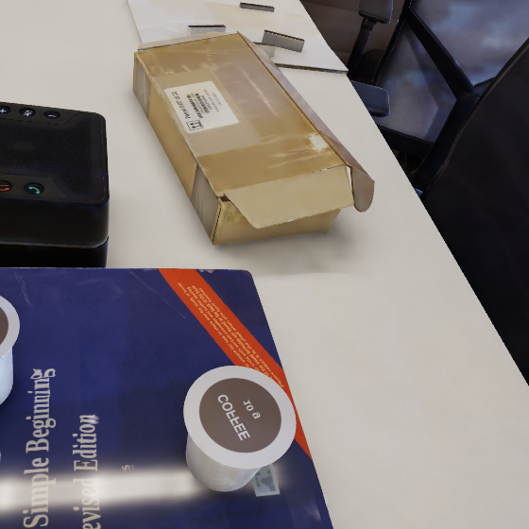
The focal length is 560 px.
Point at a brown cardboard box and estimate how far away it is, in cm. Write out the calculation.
Pixel: (221, 97)
Endpoints: (173, 168), (305, 100)
Size in the image = √((305 − 173)² + (168 − 100)²) = 148 px
Actual size ≈ 14.9 cm
Distance = focal length × actual size ÷ size in the image = 560 × 14.9 ÷ 148 = 56.4 cm
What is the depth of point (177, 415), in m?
0.298
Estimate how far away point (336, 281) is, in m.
0.477
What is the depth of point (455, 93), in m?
1.276
